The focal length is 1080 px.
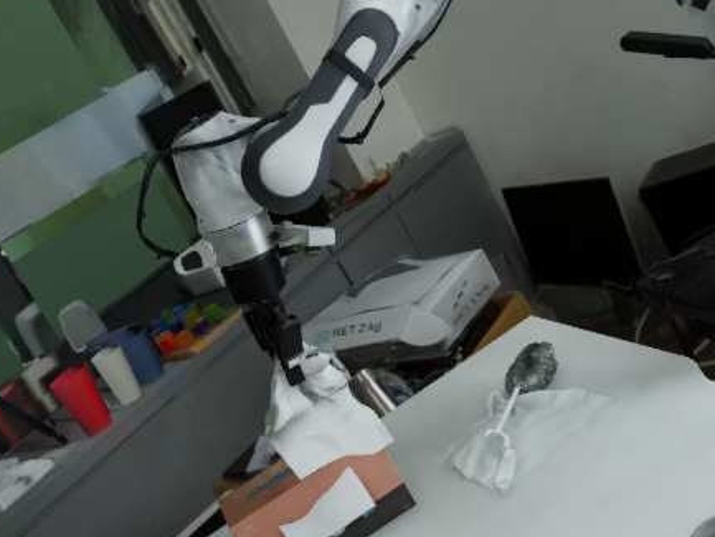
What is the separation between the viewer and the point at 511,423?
5.287ft

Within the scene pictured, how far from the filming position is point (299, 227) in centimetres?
139.7

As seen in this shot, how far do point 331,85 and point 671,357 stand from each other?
2.184 ft

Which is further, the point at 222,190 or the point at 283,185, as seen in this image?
the point at 222,190

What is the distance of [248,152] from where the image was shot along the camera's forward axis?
1.232 meters

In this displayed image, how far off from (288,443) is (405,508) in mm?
230

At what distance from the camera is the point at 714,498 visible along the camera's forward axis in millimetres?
1209

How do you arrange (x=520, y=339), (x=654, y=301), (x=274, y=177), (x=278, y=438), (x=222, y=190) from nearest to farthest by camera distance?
(x=274, y=177), (x=222, y=190), (x=278, y=438), (x=654, y=301), (x=520, y=339)

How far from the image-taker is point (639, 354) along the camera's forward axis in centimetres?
160.8

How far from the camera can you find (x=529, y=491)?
1.418 m

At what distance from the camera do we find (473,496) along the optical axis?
1479 millimetres

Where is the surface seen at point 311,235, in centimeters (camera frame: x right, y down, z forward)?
(-5.8, -4.1, 134.6)

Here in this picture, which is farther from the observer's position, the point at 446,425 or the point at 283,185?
the point at 446,425

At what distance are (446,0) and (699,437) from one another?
60.7cm

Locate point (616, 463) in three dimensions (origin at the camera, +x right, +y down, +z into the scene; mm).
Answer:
(324, 244, 1373)

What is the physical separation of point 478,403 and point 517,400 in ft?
0.379

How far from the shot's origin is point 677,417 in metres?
1.398

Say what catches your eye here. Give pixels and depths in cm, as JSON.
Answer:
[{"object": "pink tissue box", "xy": [245, 514], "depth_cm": 148.3}, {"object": "scrubber", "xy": [535, 365], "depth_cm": 165.1}, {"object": "white tissue", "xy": [319, 428], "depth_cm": 141.2}]
